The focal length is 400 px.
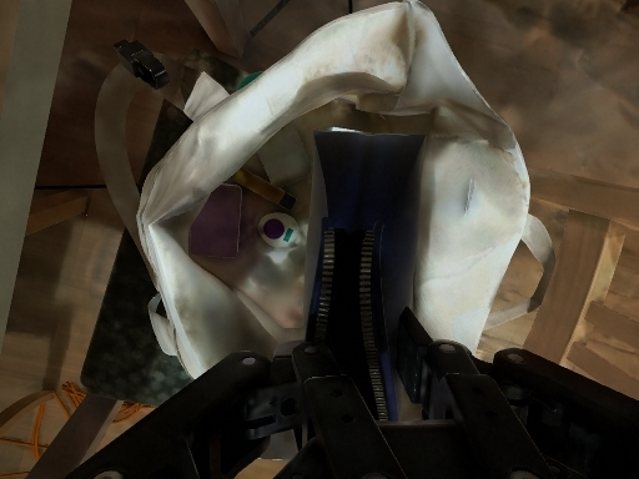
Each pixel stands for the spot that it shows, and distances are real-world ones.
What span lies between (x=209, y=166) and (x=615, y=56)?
1056 mm

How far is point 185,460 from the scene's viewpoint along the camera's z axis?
0.076m

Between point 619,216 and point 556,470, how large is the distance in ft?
1.245

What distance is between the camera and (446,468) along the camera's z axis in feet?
0.259

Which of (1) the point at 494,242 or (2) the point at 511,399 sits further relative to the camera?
(1) the point at 494,242

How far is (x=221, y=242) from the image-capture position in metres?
0.426

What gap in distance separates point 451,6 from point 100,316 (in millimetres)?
862

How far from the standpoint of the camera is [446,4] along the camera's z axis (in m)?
0.838

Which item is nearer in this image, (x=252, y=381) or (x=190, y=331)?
(x=252, y=381)

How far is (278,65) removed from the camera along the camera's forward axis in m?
0.204

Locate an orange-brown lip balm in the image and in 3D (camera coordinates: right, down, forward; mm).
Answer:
[248, 181], at (-73, -60, 417)

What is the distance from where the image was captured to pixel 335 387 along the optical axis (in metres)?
0.094

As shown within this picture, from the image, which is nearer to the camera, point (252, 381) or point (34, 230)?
point (252, 381)

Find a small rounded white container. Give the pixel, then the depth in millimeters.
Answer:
[273, 225], 427 millimeters

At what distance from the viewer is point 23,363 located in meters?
0.944

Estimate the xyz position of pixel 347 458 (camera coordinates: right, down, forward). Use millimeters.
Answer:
(5, 39, 72)

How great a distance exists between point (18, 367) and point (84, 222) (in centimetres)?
39.3

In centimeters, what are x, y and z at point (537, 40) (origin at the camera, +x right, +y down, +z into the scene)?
(47.0, -43.0, 87.3)

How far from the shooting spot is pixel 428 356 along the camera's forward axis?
12.3 centimetres
